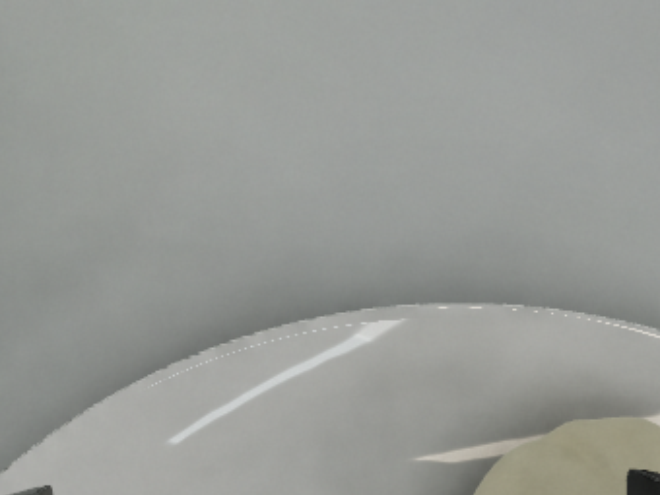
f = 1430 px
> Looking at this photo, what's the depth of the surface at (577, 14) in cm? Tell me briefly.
45.8 cm.
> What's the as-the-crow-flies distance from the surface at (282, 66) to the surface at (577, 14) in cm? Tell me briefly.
Looks like 9.5 cm.
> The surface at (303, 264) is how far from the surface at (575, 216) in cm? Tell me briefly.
approx 8.0 cm
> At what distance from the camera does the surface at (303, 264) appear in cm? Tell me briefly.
Roughly 40.7 cm from the viewpoint.
